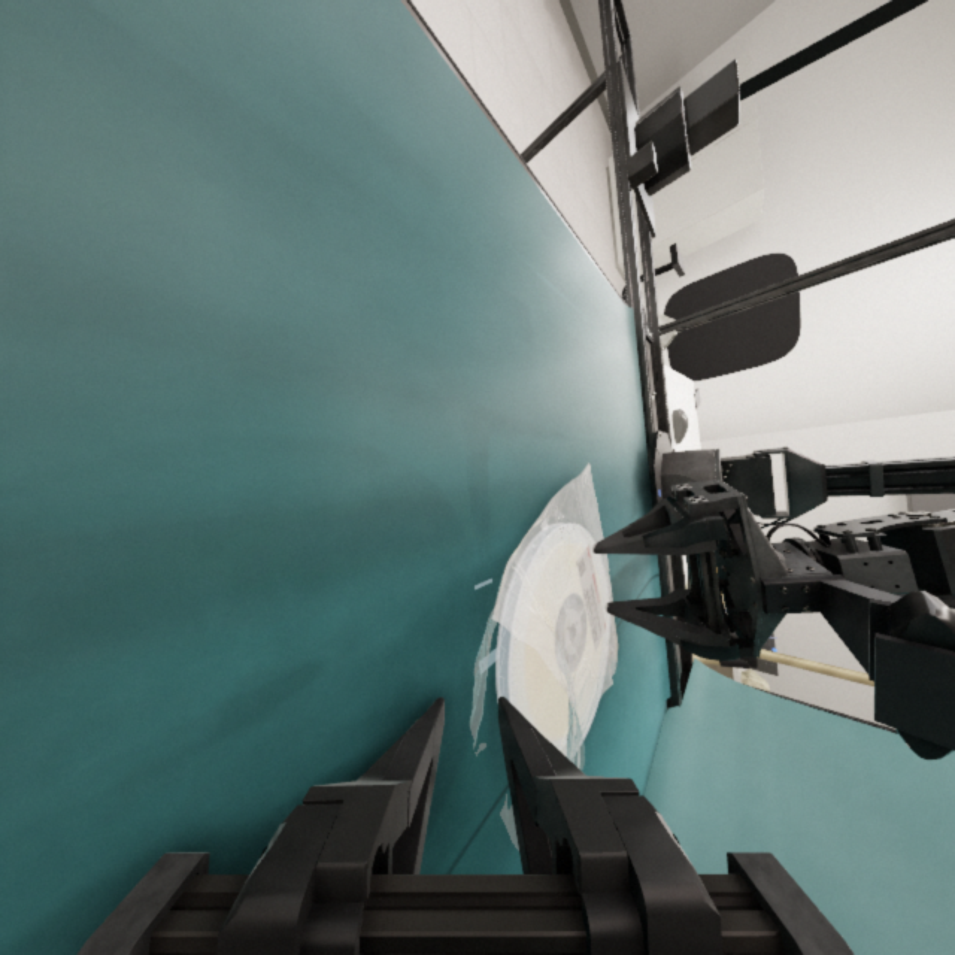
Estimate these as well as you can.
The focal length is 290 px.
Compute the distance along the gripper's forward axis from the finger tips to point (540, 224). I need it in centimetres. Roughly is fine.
The approach-axis offset between the TCP and point (540, 224) is 10 cm.
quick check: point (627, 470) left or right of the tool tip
From the hand's current position, point (627, 470) is to the right.
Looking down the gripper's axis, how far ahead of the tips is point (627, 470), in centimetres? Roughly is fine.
To be level with point (627, 470), the gripper must still advance 28 cm.
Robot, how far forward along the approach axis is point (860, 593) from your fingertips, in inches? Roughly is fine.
Along the gripper's pointing direction, point (860, 593) lies ahead of the fingertips by 1 in.
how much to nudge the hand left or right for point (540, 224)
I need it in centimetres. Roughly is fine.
The side offset from the fingertips to point (540, 224) works out to 6 cm to the right.
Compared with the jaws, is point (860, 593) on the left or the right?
In the photo, point (860, 593) is found to the right of the gripper.
